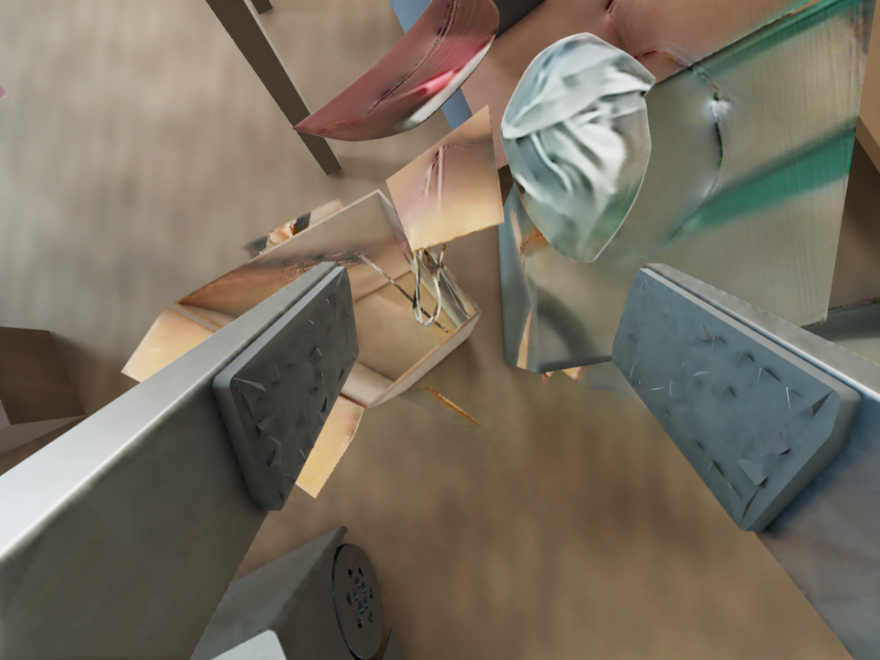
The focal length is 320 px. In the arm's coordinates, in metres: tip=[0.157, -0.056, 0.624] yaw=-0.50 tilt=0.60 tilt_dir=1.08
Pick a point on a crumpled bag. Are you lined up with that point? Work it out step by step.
Crumpled bag: pixel (559, 160)
Where the gripper would land if it went straight down: (459, 358)
Offset right in the picture ≈ 0.091 m
Offset up in the picture ≈ 0.188 m
Picture right, in the arm's axes = (cos(yaw), sin(yaw)) = (cos(-0.50), sin(-0.50)) = (0.878, -0.479)
Picture up, in the arm's axes = (-sin(yaw), cos(yaw)) = (0.479, 0.878)
Move = offset right · picture right + offset up · picture up = 0.091 · (0.878, -0.479) + 0.188 · (0.479, 0.878) = (0.170, 0.121) m
New position = tip + move = (0.157, -0.056) + (0.170, 0.121) = (0.327, 0.065) m
Length of the move = √(0.170² + 0.121²) = 0.209 m
Lined up (within 0.02 m)? 0.209 ≥ 0.02, so no
